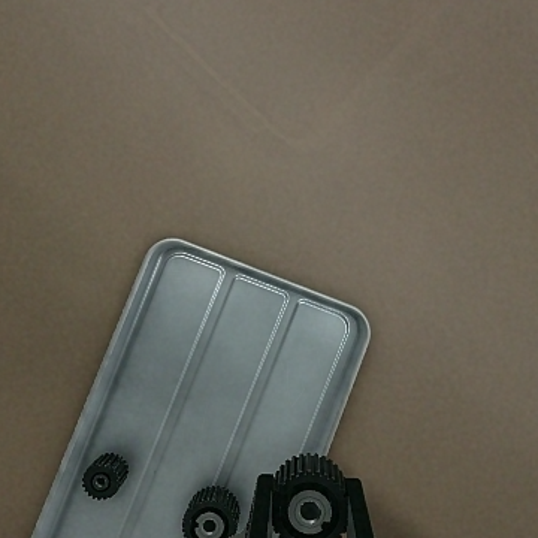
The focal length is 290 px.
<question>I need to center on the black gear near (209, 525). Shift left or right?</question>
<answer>Left.</answer>
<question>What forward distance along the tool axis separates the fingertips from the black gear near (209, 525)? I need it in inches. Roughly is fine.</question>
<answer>2 inches.</answer>
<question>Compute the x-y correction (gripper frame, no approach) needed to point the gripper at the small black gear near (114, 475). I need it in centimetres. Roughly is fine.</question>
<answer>Left by 11 centimetres, down by 3 centimetres.</answer>
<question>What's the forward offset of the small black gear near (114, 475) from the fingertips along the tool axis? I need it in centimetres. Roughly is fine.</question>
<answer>5 centimetres.</answer>
